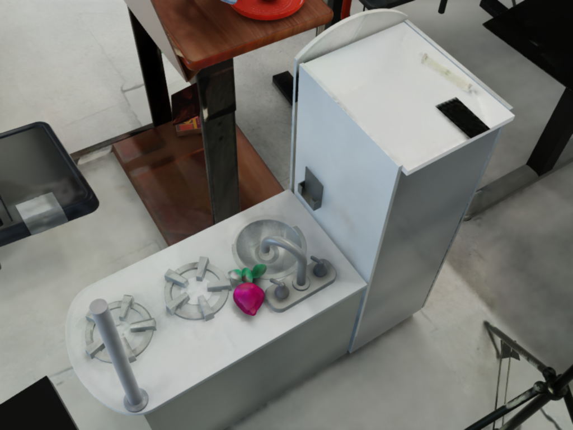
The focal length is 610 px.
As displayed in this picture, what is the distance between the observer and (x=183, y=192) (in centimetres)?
189.8

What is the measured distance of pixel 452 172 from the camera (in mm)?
1108

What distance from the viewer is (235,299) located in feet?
3.964

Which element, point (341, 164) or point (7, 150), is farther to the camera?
point (7, 150)

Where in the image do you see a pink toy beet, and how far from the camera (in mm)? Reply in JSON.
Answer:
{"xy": [242, 298], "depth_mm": 1201}

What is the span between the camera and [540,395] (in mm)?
1246

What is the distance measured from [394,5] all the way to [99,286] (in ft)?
2.938

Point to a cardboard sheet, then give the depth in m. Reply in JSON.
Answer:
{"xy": [140, 8], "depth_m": 1.264}

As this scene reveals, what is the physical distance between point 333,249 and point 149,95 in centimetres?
94.3

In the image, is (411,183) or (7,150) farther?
(7,150)

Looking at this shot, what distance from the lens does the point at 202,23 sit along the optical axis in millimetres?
1294

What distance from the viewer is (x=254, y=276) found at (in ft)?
4.099

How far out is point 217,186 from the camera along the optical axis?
5.336 feet

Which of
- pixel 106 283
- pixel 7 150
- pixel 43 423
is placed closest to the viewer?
pixel 43 423

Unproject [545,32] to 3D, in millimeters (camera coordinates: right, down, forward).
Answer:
(575, -406, 1353)

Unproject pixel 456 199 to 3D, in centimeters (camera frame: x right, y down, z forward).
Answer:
(34.1, -3.1, 121.7)

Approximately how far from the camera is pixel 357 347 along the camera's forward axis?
1.577 meters

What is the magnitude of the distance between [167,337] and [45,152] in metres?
0.713

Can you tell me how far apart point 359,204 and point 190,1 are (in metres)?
0.599
